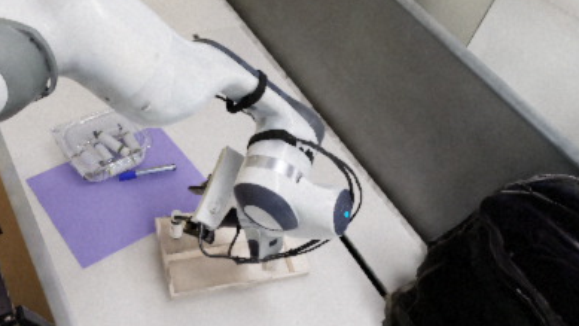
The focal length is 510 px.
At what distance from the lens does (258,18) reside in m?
1.48

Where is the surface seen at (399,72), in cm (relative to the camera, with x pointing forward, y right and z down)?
(107.2, 22.5, -18.4)

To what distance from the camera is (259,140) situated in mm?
712

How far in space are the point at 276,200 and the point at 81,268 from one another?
0.50 metres

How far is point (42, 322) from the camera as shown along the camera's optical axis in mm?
823

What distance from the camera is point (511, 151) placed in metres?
0.90

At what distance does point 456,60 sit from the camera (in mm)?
945

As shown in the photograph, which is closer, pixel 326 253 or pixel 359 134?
pixel 326 253

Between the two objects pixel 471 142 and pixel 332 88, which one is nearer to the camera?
pixel 471 142

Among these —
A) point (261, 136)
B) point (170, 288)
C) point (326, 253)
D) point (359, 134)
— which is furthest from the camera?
point (359, 134)

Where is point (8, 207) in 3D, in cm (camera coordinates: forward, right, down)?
(178.8, -103.1, 16.3)

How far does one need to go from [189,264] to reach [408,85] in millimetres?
574

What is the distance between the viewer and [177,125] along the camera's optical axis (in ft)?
4.06

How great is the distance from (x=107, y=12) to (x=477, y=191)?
0.76 meters

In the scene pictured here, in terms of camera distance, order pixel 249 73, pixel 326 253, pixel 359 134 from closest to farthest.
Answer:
pixel 249 73
pixel 326 253
pixel 359 134

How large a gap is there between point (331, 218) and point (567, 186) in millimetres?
323

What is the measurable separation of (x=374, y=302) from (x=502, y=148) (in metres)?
0.39

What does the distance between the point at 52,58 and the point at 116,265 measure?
0.60 m

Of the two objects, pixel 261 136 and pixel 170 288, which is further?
pixel 170 288

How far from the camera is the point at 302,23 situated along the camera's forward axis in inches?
51.39

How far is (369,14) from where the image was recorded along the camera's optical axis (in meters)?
1.09

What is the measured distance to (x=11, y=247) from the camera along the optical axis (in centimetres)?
169.1

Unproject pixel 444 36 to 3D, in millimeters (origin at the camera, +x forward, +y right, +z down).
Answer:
(963, 281, -229)
